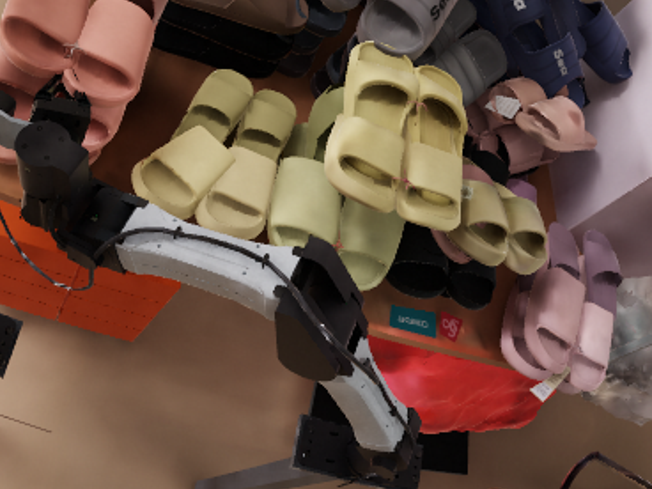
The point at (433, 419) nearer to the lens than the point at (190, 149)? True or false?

false

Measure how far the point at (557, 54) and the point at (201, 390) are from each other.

1166 millimetres

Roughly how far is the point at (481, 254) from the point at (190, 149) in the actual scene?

438 millimetres

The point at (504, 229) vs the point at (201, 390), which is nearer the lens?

the point at (504, 229)

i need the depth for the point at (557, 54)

1170 millimetres

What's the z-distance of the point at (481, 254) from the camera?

958 millimetres

